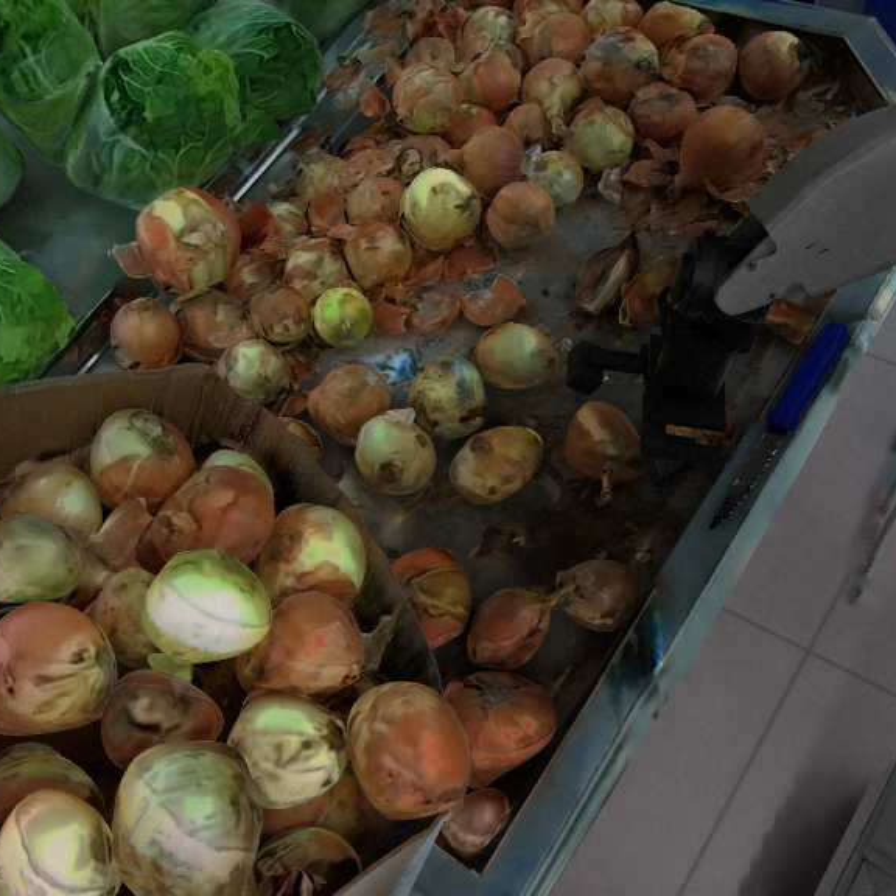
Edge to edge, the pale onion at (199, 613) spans 4 inches.
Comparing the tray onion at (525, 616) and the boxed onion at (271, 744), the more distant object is the tray onion.
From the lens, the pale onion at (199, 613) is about 27 inches away.
